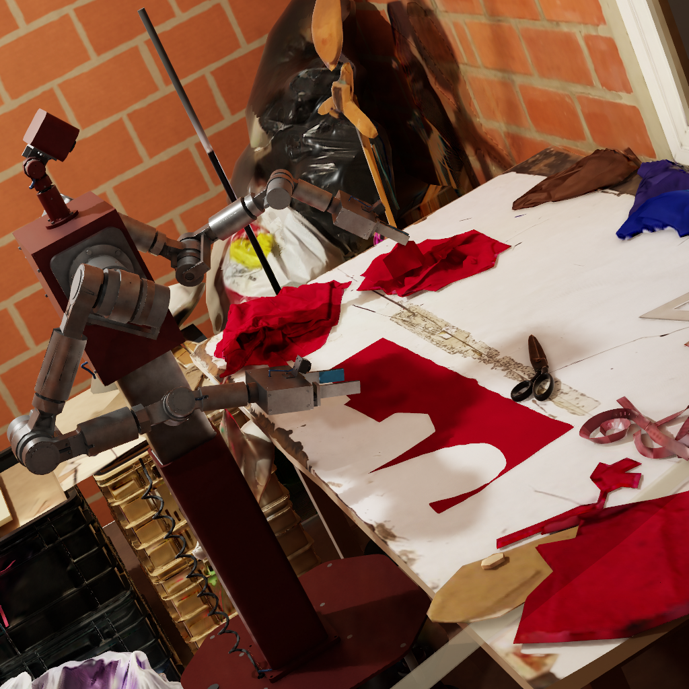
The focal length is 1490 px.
Measured from the camera, is the blue fabric located at (x=652, y=214) farther than pixel (x=611, y=515)?
=> Yes
Measured from the camera, is the large red fabric sheet located at (x=392, y=388) farther than the pink measuring tape located at (x=630, y=413)?
=> Yes
Measured from the camera, is pixel (x=673, y=533) farther than pixel (x=340, y=666)?
=> No
Measured from the camera, is pixel (x=325, y=334) farther than pixel (x=134, y=153)?
=> No
Report the depth value at pixel (x=93, y=648). Give it in m. Just the number.
=> 3.71
